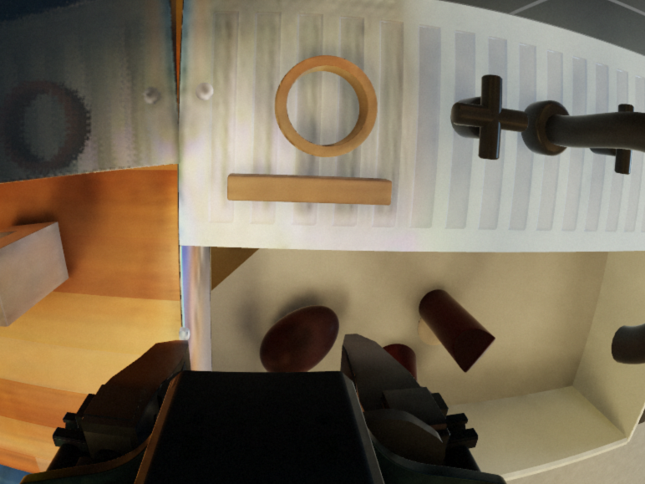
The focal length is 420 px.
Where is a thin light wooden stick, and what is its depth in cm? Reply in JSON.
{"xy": [289, 187], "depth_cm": 16.8}
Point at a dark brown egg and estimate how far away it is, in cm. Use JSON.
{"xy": [307, 340], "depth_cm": 25.1}
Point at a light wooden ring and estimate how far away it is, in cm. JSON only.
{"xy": [346, 145], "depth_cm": 15.9}
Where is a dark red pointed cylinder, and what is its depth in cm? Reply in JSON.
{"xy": [460, 328], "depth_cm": 22.6}
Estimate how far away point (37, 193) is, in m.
0.18
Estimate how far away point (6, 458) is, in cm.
21.2
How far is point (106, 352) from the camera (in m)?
0.19
